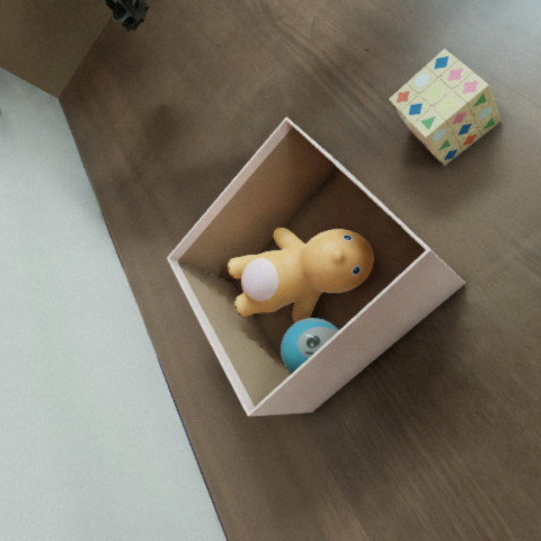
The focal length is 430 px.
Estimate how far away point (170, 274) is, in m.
0.590
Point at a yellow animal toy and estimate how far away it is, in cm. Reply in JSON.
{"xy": [272, 272], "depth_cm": 39.2}
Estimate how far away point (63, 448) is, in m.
0.386
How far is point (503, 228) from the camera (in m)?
0.348
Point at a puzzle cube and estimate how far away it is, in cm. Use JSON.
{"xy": [438, 95], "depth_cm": 34.9}
